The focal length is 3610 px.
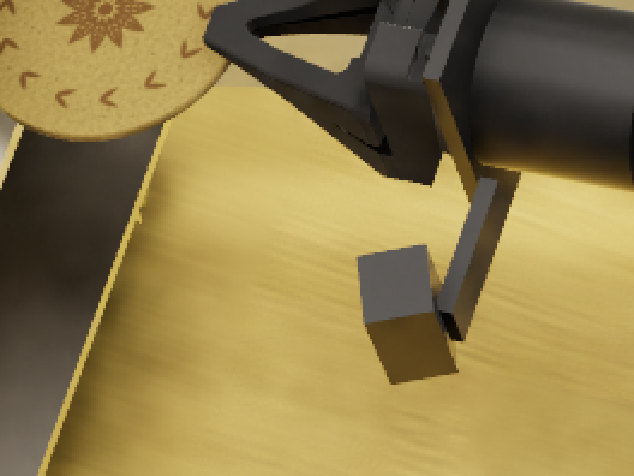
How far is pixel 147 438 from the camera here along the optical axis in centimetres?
154.1

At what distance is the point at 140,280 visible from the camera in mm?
1572

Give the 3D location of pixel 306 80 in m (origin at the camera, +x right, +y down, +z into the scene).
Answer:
(-0.003, -0.051, 1.161)

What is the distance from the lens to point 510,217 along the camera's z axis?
159.0cm

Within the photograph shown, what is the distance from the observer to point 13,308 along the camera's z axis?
1.422 meters

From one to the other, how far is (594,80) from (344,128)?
0.284ft

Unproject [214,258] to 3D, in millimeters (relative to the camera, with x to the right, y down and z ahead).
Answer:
(-44, 9, 1577)

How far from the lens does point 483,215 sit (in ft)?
3.705

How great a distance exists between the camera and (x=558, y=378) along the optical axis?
155.8 centimetres

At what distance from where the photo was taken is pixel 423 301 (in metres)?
1.106

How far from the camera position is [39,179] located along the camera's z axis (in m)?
1.446

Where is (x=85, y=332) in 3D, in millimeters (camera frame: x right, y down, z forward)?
(-91, 37, 1419)

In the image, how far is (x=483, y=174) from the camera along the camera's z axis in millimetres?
1167
